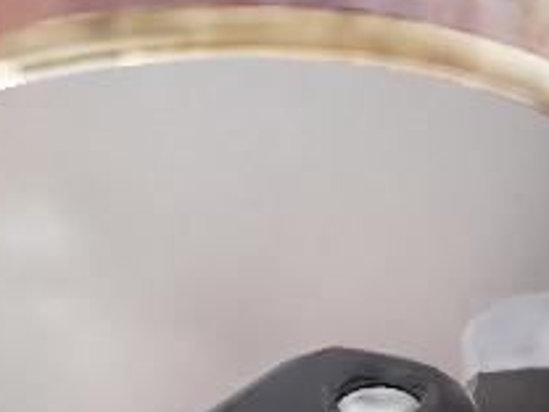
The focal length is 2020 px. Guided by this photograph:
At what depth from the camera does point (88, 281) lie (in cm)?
21.7

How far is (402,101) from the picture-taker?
8.50 inches

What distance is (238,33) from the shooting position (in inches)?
4.66

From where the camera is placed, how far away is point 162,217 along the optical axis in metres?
0.22

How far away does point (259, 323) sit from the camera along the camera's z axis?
21.1 centimetres

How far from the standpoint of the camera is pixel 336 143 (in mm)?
219

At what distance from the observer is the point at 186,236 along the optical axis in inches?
8.63

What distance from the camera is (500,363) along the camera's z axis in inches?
5.27

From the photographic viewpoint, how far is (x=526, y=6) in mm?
127
